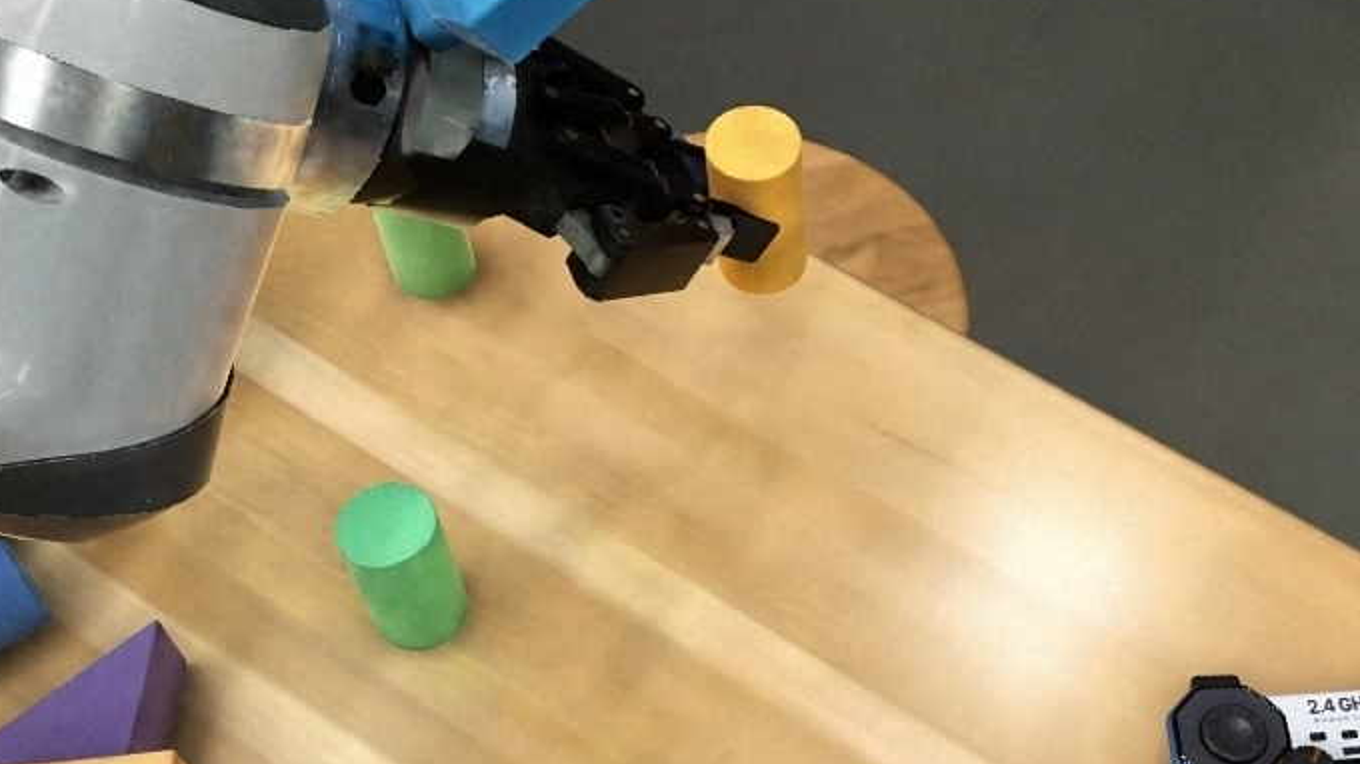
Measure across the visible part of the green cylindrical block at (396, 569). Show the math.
Actual size ~ 3.8 cm
Edge pixels: (358, 587), (449, 546)
Apparent size = sqrt((449 - 358)**2 + (587 - 546)**2) = 100 px
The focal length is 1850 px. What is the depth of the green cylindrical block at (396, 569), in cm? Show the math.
Distance = focal length * actual size / apparent size = 1850 * 3.8 / 100 = 70.3 cm
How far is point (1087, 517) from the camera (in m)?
0.81
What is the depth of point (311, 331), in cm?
84.9
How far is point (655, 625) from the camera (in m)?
0.78
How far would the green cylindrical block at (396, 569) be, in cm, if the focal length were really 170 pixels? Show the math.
Distance = focal length * actual size / apparent size = 170 * 3.8 / 100 = 6.5 cm
